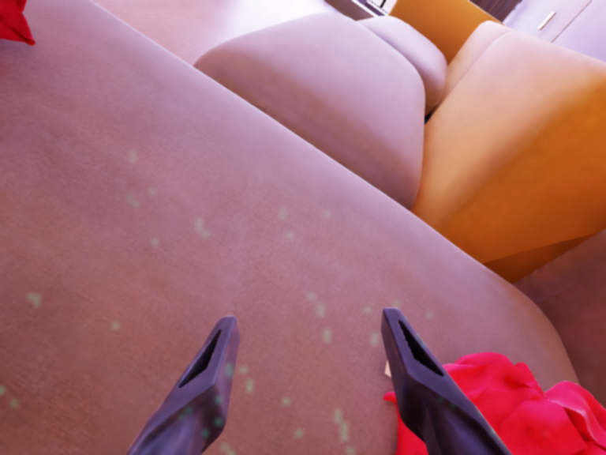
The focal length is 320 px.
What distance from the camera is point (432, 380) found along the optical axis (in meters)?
0.065

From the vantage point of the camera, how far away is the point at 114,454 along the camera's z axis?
186 millimetres

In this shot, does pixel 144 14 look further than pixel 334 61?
Yes

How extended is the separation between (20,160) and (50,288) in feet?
0.378

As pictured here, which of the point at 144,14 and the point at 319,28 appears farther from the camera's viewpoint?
the point at 144,14

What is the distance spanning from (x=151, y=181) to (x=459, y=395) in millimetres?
295

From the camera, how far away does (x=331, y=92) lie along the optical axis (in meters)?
0.730

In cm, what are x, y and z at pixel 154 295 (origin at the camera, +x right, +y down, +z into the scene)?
(-10.9, 5.0, 23.5)

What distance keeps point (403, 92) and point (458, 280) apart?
0.795 m

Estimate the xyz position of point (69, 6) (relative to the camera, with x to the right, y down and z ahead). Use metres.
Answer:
(-0.320, -0.302, 0.440)

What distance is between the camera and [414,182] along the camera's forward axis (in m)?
0.738

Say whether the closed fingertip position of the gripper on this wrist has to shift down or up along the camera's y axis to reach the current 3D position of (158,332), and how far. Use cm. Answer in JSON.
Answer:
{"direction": "down", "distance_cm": 5.0}

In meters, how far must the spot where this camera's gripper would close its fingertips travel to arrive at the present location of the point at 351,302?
0.227

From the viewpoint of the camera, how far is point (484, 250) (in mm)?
631

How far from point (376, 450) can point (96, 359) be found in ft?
0.684

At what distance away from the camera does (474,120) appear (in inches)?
33.96

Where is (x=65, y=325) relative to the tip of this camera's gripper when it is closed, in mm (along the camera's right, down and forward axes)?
(-154, 40, 112)

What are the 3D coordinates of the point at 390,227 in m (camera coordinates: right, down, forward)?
(0.118, -0.001, 0.435)

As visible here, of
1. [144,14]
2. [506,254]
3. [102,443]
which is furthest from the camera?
[144,14]

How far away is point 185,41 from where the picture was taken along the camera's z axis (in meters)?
1.337

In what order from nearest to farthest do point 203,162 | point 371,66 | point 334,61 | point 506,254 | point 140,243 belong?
point 140,243
point 203,162
point 506,254
point 334,61
point 371,66

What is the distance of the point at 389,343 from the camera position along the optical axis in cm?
8.3

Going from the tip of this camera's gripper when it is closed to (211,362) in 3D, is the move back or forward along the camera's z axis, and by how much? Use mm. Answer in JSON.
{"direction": "back", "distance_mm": 20}

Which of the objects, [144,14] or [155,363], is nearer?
[155,363]

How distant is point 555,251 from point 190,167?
0.640 m

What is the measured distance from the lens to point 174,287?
244 millimetres

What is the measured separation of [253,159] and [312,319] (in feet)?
0.661
